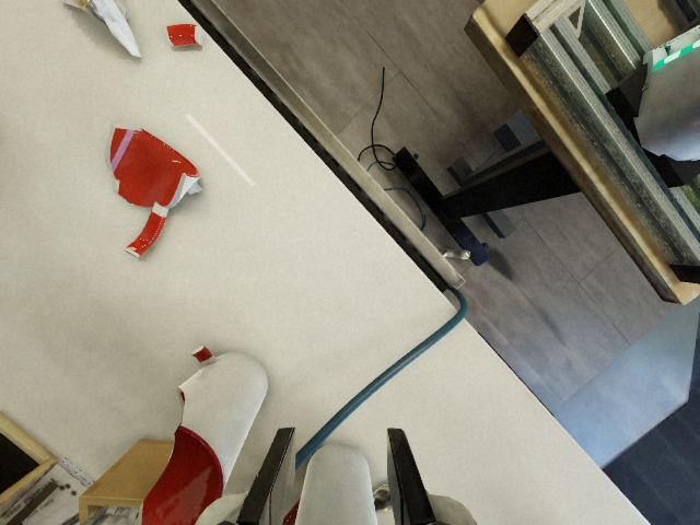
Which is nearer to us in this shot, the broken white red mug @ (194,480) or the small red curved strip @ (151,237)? the broken white red mug
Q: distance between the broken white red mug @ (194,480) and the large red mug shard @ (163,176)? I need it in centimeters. 28.6 centimetres
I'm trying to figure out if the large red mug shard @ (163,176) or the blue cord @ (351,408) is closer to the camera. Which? the blue cord
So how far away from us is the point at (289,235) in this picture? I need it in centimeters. 24.7 centimetres
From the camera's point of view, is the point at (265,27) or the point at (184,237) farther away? the point at (265,27)
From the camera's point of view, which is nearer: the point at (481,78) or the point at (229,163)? the point at (229,163)
